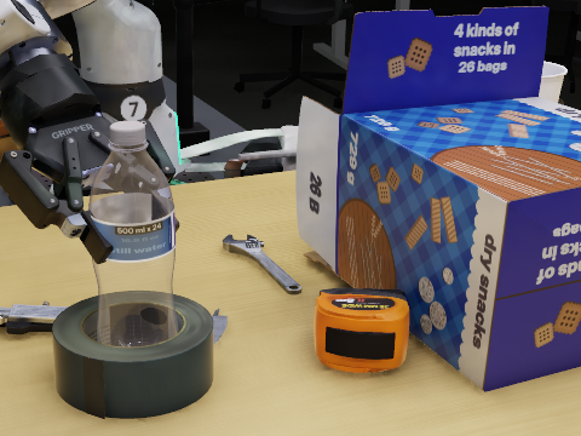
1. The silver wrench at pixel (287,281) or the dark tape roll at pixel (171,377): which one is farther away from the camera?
the silver wrench
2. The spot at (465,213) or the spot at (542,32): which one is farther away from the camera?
the spot at (542,32)
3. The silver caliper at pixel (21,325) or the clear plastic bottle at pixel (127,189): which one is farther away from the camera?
the silver caliper
